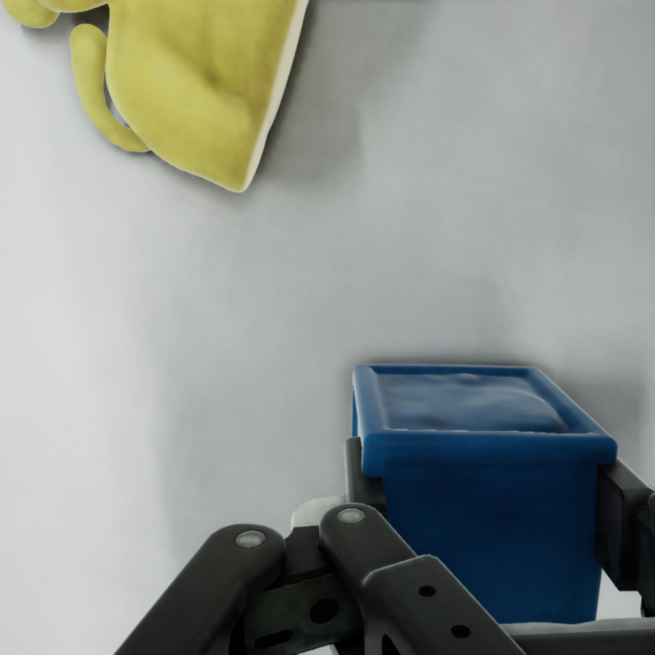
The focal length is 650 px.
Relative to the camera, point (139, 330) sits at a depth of nineteen centimetres.
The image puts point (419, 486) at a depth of fourteen centimetres.
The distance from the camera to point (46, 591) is twenty-one centimetres.
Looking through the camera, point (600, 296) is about nineteen centimetres away.
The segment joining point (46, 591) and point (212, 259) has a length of twelve centimetres.
